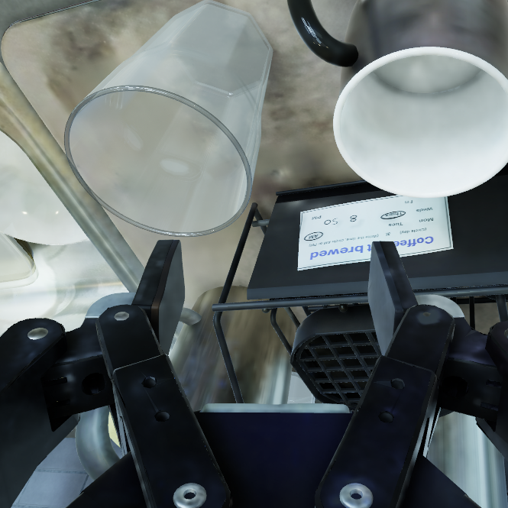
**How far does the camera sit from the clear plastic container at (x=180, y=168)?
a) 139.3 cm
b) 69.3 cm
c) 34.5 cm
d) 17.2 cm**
c) 34.5 cm

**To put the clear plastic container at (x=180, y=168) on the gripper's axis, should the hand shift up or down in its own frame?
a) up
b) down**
b) down

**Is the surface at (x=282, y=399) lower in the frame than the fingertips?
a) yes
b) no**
a) yes

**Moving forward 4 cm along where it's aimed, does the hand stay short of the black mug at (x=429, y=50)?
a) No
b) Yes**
b) Yes

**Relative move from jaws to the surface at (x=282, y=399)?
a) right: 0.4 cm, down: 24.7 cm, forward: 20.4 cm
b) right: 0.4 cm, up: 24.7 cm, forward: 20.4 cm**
a) right: 0.4 cm, down: 24.7 cm, forward: 20.4 cm

